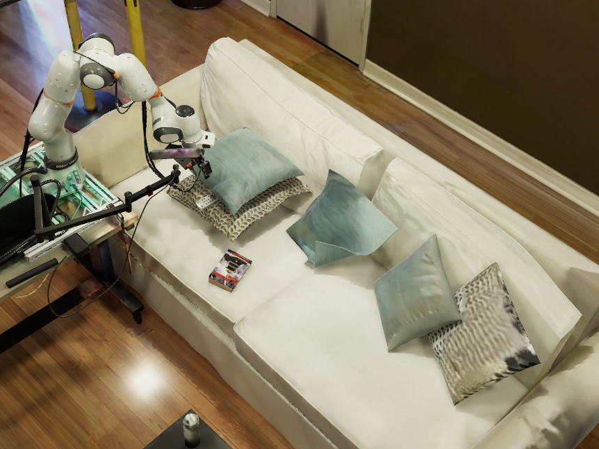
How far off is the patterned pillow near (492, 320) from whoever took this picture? The scene depth at the patterned pillow near (492, 320) is 2.98 meters.
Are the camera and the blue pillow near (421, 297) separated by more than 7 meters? No.
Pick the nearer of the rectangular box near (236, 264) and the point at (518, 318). In the depth comparison of the rectangular box near (236, 264) and the point at (518, 318), the closer one is the point at (518, 318).
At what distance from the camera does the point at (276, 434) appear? The range from the camera to the point at (276, 434) is 3.49 meters.
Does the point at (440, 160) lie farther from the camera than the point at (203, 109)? Yes.
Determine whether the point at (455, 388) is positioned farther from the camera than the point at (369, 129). No.
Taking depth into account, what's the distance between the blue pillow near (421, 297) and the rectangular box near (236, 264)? The 3D distance between the blue pillow near (421, 297) and the rectangular box near (236, 264) comes to 0.78 meters.
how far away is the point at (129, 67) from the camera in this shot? The depth of the point at (129, 67) is 2.89 meters.
